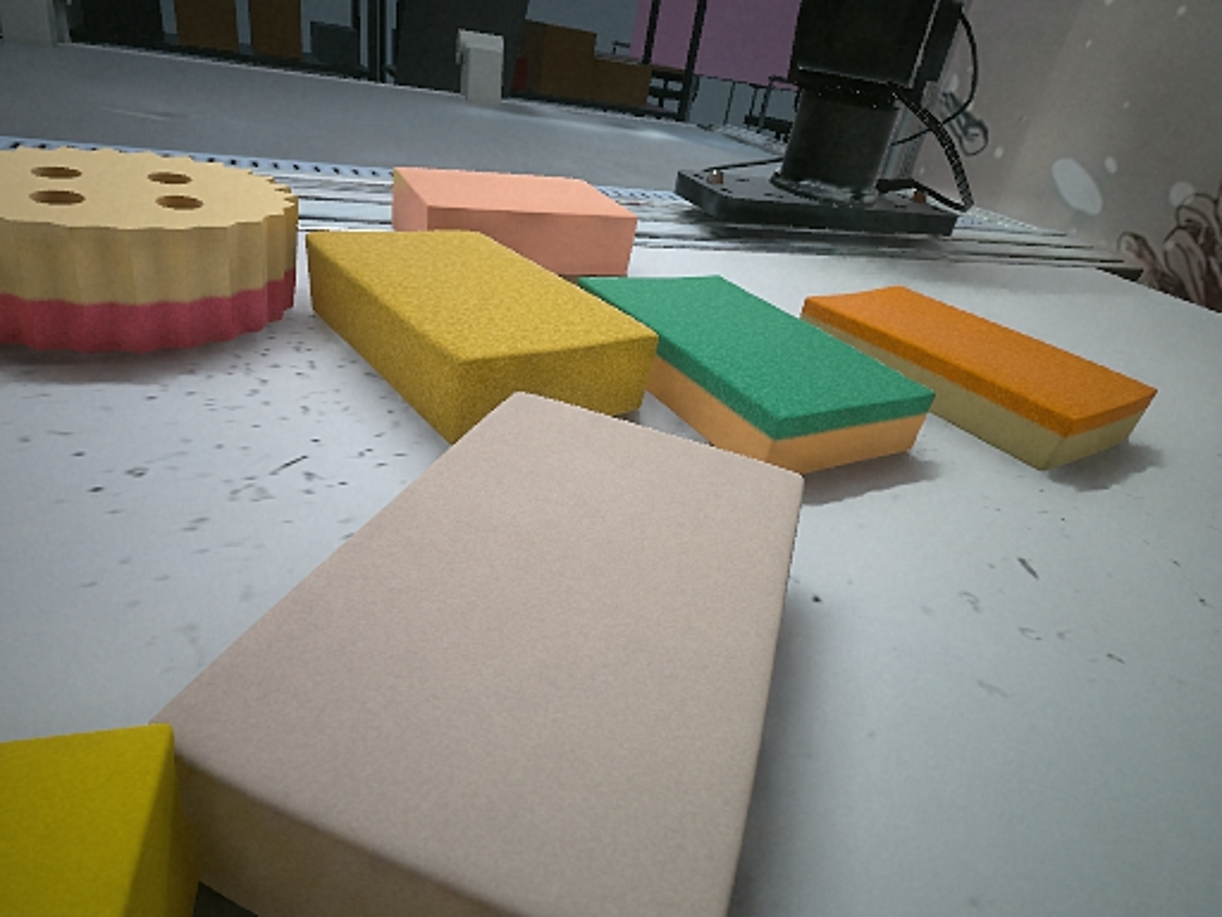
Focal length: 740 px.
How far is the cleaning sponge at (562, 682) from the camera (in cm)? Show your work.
True size ≈ 7.0 cm
Edges: (248, 630), (765, 717)
Size in the image = sqrt((765 - 248)^2 + (717 - 630)^2) = 524 px
Depth = focal length * true size / size in the image = 740 * 7.0 / 524 = 9.9 cm
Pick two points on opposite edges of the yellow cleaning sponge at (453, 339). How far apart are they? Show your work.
True size ≈ 10.1 cm
Edges: (343, 339), (658, 339)
Size in the image = 658 - 343 = 315 px
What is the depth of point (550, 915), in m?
0.074
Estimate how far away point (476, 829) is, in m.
0.081
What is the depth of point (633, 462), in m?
0.156
